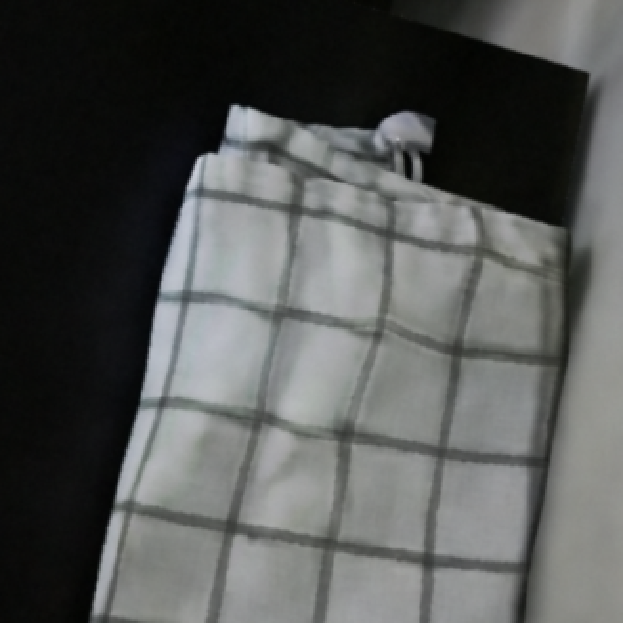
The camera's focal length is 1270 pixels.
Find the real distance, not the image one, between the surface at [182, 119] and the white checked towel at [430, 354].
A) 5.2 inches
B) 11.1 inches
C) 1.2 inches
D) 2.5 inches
A)
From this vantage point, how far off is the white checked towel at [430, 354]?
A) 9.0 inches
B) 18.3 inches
B)
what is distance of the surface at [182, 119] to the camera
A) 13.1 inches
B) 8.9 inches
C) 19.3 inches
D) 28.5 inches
C)
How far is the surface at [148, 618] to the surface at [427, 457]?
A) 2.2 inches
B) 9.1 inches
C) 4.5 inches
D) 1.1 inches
C)
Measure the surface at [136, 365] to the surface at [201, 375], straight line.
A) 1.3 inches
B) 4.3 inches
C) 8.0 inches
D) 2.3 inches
A)
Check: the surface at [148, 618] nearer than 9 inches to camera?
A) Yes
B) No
B)
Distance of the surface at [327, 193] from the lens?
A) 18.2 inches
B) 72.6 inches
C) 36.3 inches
A)
